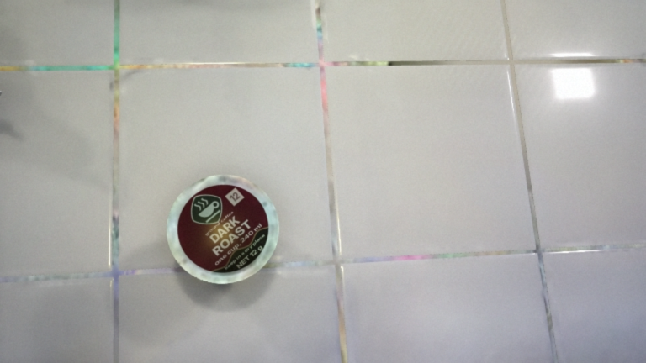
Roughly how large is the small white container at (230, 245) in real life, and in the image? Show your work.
Real size: about 5.0 cm
Opposite edges: (166, 229), (279, 229)
Size in the image = 279 - 166 = 113 px
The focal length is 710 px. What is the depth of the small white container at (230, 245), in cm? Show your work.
Depth = focal length * real size / size in the image = 710 * 5.0 / 113 = 31.4 cm
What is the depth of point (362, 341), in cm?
36.2
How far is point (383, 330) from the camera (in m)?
0.365
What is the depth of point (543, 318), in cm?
37.7
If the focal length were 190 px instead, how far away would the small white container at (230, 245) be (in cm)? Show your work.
Depth = focal length * real size / size in the image = 190 * 5.0 / 113 = 8.4 cm
